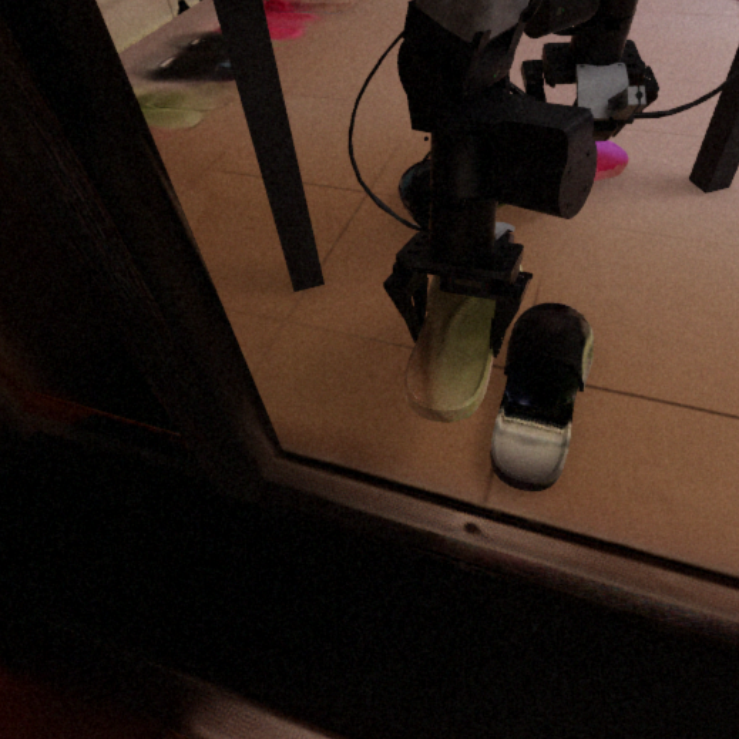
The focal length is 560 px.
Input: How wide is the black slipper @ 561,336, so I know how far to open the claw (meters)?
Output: 0.07 m.
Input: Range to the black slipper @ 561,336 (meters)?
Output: 0.60 m.
